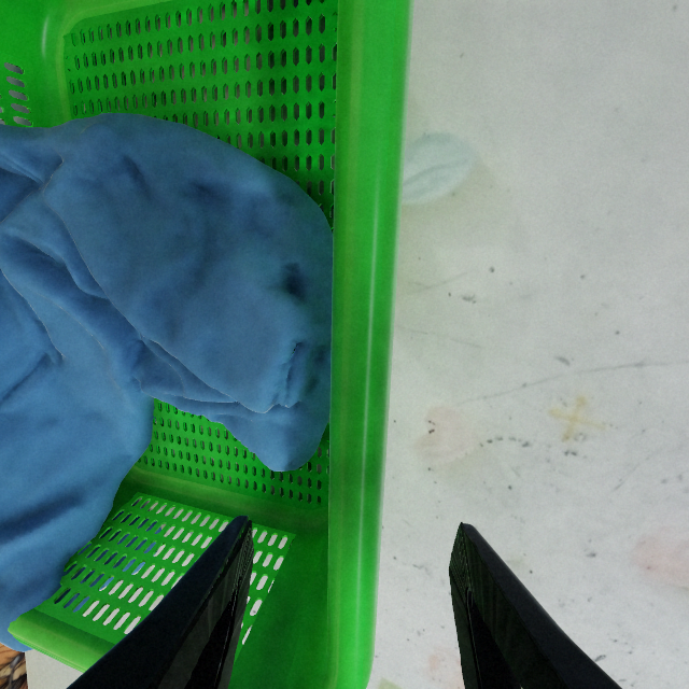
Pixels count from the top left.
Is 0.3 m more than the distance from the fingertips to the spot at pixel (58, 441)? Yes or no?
Yes.
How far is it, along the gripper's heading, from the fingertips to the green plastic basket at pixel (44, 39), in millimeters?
194 mm.
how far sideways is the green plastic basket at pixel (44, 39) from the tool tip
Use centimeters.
Left: 18.1 cm.
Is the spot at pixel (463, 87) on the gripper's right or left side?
Right.
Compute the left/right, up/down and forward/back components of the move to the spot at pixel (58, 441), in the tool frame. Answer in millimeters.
Left: 188 mm, down: 62 mm, forward: 113 mm.
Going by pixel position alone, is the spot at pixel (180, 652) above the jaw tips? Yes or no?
No.
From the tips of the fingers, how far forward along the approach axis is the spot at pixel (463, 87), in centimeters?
12.8 cm.
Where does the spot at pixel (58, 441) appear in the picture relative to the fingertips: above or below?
Above.
